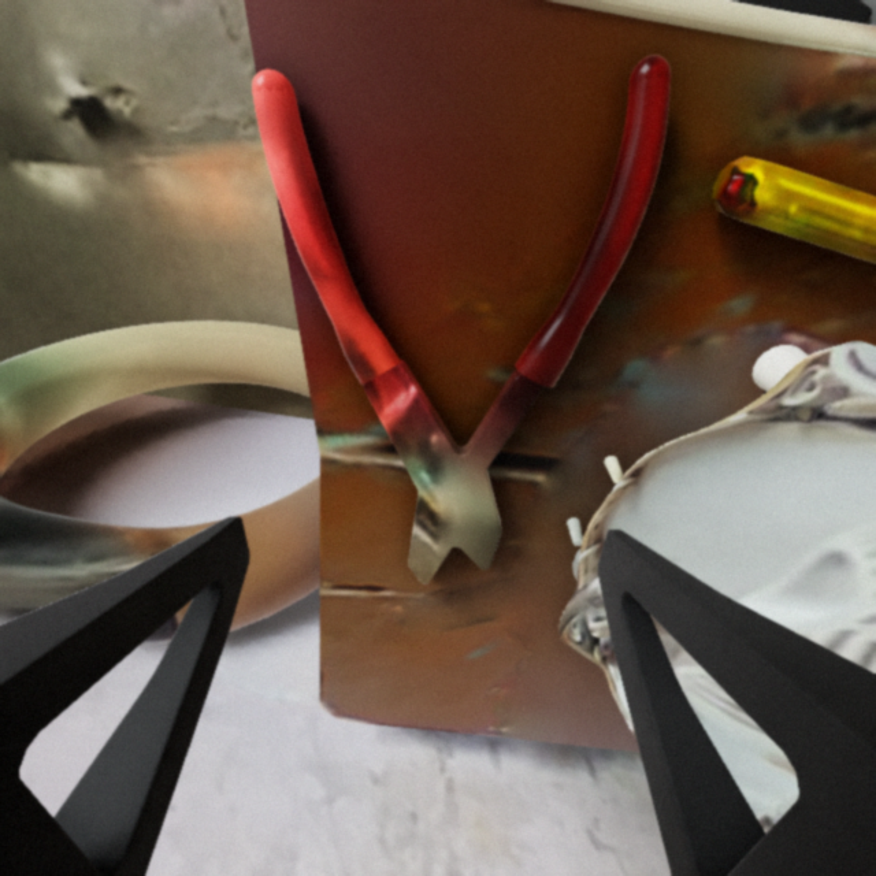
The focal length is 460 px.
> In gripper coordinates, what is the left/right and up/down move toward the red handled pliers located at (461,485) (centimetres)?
right by 1.4 / down by 4.5
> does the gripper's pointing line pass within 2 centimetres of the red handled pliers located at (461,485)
No.
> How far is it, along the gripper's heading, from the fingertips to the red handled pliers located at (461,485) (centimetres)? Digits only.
8.5
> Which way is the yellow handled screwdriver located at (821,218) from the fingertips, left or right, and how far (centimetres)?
right by 13.2
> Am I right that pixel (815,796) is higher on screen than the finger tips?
No.
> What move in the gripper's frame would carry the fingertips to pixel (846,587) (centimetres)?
right by 17.5 / down by 7.2 / forward by 5.0
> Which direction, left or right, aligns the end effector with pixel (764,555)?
right
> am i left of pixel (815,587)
Yes.
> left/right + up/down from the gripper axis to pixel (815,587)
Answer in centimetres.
right by 16.6 / down by 7.6
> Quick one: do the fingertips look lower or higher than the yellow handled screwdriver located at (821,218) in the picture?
Lower.
